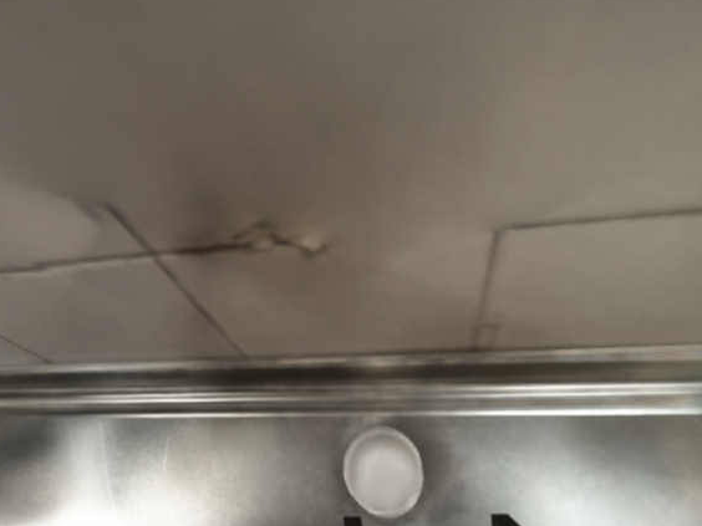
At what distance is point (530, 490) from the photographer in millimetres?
282

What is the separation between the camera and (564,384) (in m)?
0.32

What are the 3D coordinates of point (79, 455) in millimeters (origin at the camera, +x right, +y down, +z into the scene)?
(-250, 179, 340)

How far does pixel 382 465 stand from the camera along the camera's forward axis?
11.10 inches

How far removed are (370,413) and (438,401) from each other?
0.188 feet

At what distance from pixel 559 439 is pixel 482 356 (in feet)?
0.29

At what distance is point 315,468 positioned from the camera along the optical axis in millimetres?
309

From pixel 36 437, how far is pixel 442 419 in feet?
1.25

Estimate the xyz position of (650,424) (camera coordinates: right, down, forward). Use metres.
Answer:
(0.216, 0.119, 0.298)

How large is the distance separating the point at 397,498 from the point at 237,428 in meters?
0.15

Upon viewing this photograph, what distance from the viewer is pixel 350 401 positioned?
0.33 m

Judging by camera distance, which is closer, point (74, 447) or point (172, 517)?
point (172, 517)

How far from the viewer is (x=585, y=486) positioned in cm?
28.0

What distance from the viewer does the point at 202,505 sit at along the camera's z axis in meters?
0.30

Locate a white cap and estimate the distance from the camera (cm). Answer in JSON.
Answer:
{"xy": [395, 479], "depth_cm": 27.6}

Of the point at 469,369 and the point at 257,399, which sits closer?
the point at 469,369

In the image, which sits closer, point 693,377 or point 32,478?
point 693,377

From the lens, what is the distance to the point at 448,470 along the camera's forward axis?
296 millimetres
